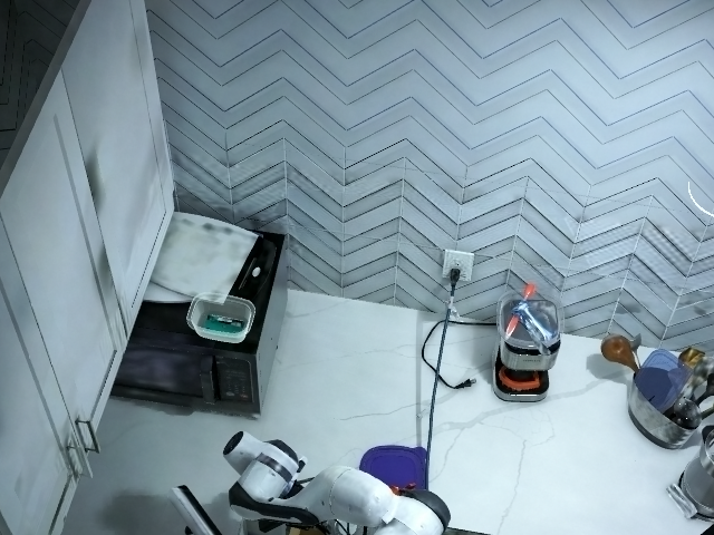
Query: Is the spot at pixel (38,488) more in the foreground than the spot at pixel (305,290)?
Result: Yes.
Query: From the viewpoint of this shot, is the utensil container located at (666,428) under 7 m away?
Result: Yes.
Query: Is the clear plastic container located at (232,304) less than 7 m from the camera?
Result: Yes.
Query: Find the depth of the wooden spoon located at (614,346).
Result: Roughly 3.19 m from the viewpoint.
Query: Which sits closer to the camera, the spot at pixel (285,495) or the spot at pixel (406,411), in this frame?
Result: The spot at pixel (285,495), by the look of it.
Query: depth of the spot at pixel (475,221)
Result: Somewhere near 3.16 m.
Query: Depth reading at the spot at pixel (257,208)?
Result: Its depth is about 3.29 m.
Query: how far away is the spot at pixel (649,524) from the camera in this shot
Result: Approximately 3.15 m.
